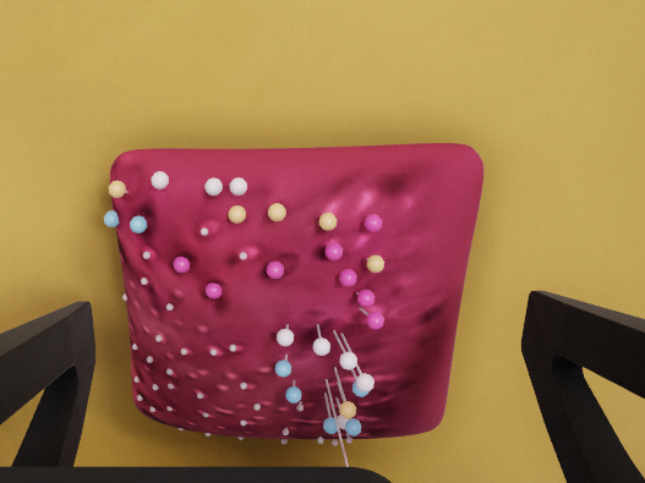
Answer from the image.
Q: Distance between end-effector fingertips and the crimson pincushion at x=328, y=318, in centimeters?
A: Around 0.9 centimeters.
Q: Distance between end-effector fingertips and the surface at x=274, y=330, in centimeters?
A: Around 1.1 centimeters.
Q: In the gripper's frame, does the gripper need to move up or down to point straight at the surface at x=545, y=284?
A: Down.
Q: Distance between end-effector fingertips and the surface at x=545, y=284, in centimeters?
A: Around 8.6 centimeters.
